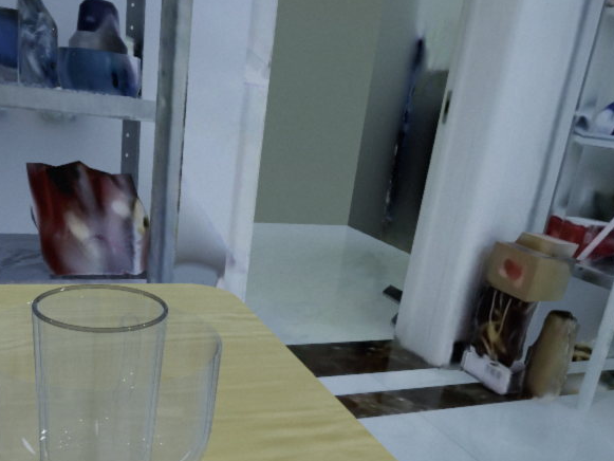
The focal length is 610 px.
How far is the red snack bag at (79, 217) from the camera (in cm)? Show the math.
Real size ≈ 22.7 cm
Edge pixels: (31, 217), (147, 217)
Size in pixels = 147 − 31 = 116 px
Distance from the camera = focal length × real size ÷ size in pixels = 610 × 22.7 ÷ 116 = 119.4 cm
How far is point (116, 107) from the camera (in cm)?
114.1
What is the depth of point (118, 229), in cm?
124.5
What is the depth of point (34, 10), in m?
1.119
